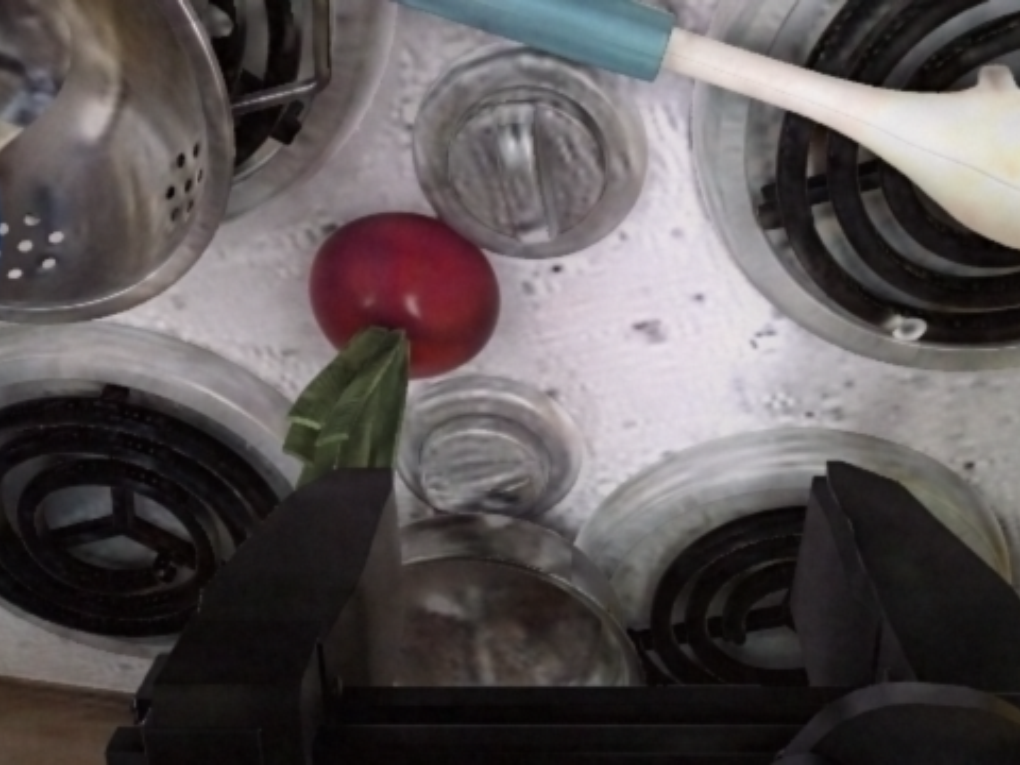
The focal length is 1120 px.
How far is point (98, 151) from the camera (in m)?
0.234
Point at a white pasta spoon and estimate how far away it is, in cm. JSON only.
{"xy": [980, 175], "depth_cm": 21.9}
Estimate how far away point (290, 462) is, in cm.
31.2
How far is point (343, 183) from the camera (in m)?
0.269
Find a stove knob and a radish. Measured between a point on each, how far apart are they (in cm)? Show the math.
Stove knob: at (534, 147), depth ≈ 24.0 cm
Radish: at (404, 290), depth ≈ 26.5 cm
Gap in the image plane ≈ 4.2 cm
Depth gap = 26.5 − 24.0 = 2.5 cm
Distance = √(gap in the image plane² + depth gap²) = √(4.2² + 2.5²) = 4.9 cm
